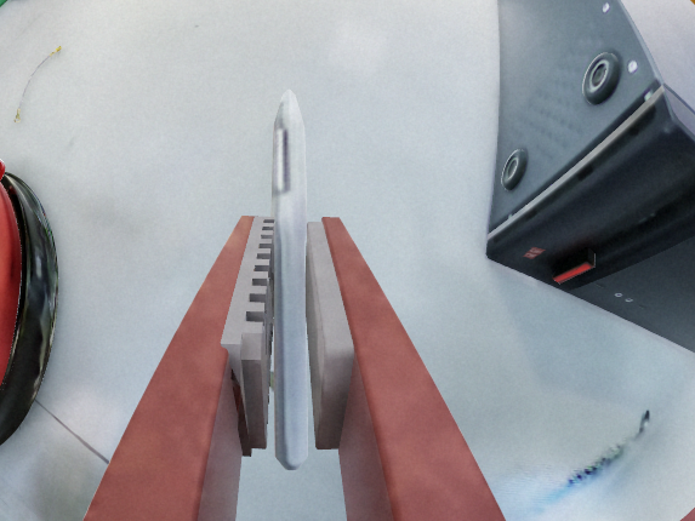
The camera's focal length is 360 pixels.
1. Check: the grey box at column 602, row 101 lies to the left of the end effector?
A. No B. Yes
A.
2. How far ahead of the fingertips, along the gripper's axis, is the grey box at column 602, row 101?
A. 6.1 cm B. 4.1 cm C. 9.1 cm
A.
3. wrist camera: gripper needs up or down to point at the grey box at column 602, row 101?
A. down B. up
B.
